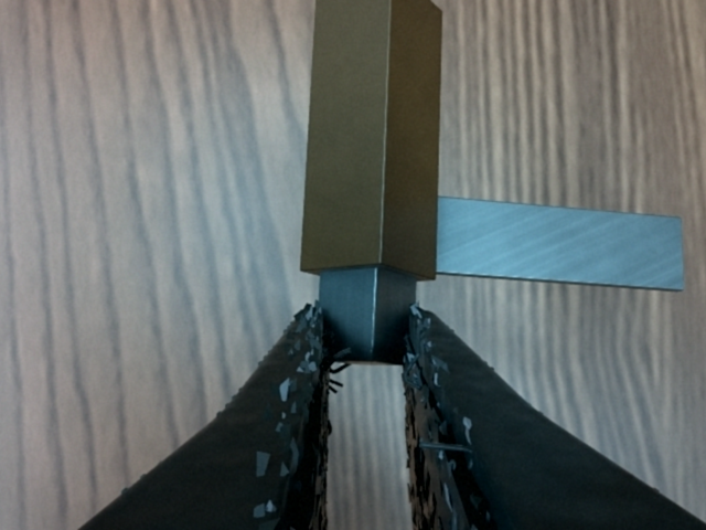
Which one is less deep in the scene, the spot at 622,142 or the spot at 337,210?
The spot at 337,210.
From the camera's point of view, which is nearer: the brown rectangular block at 381,237 or the spot at 552,1?
The brown rectangular block at 381,237.
Quick one: depth of the spot at 298,297, in centimeters?
~18.6 cm.
What's the range from the camera to the spot at 359,476, in centimeters?
~18.0 cm.
What is the distance between the brown rectangular block at 381,237 and the spot at 552,1, measured point to point, in centimeters?
~14.5 cm.
How far from the camera would you say the spot at 232,216 is, in centimeters?
~18.8 cm.
Distance between the spot at 622,142 and the spot at 232,216 please
Answer in centimeters.
~11.1 cm.
Depth of the spot at 589,99 from the viewer, in centimeters?
~19.9 cm.
